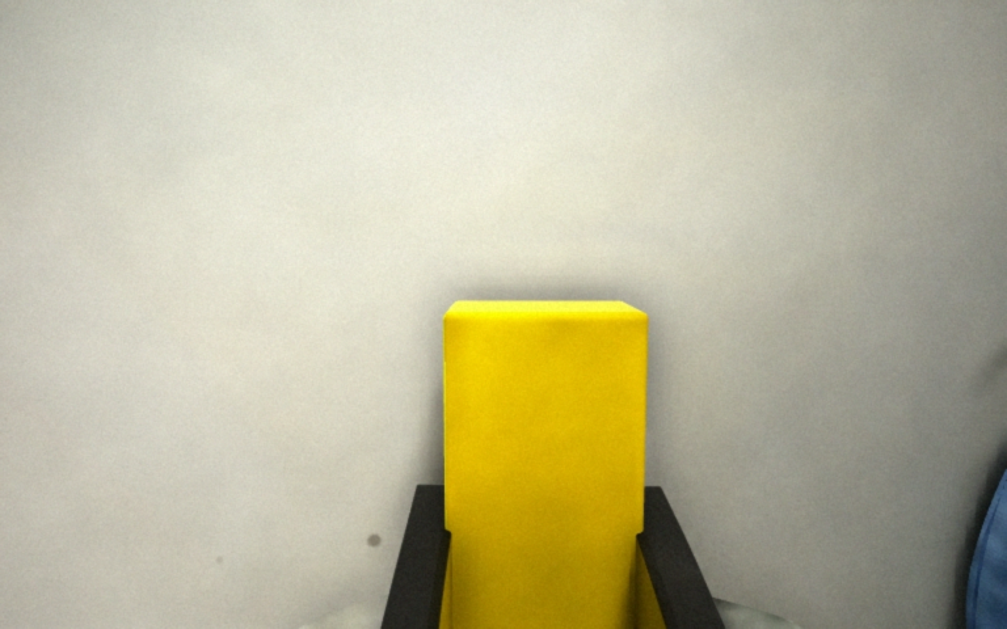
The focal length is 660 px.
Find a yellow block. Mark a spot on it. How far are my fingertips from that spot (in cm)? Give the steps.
Where the fingertips would meet: pixel (538, 539), depth ≈ 10.8 cm
Yellow block: pixel (517, 532), depth ≈ 9.2 cm
Forward = object depth − fingertip depth = 9.2 − 10.8 = -1.6 cm
Right of the fingertips ≈ -0.4 cm
Down from the fingertips ≈ -0.7 cm
Total distance = √(forward² + right² + down²) = √((-1.6)² + (-0.4)² + (-0.7)²) = 1.8 cm
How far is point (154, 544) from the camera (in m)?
0.12
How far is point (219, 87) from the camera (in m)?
0.11
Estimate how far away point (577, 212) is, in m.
0.12
